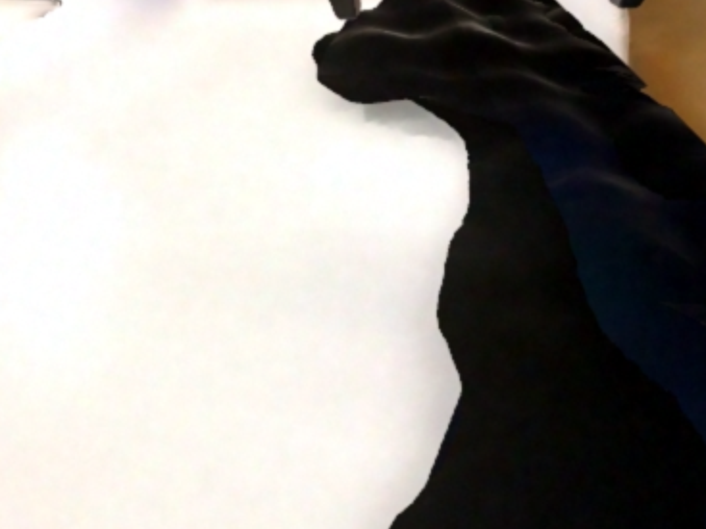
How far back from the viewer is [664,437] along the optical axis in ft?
0.451

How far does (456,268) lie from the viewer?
0.183 metres

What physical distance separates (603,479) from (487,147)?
141 millimetres

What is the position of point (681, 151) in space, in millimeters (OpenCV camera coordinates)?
(110, -39, 215)

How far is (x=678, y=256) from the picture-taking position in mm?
170

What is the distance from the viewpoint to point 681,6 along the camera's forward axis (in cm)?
32.9

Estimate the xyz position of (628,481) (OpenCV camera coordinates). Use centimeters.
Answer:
(5.1, 3.9, 12.9)

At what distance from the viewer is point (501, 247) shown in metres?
0.196

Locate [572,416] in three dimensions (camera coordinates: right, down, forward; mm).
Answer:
(45, 30, 142)

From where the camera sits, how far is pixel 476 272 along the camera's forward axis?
0.180 m

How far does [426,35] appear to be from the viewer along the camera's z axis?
0.296 meters

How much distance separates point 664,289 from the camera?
0.159 metres

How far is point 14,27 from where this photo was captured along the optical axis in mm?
385
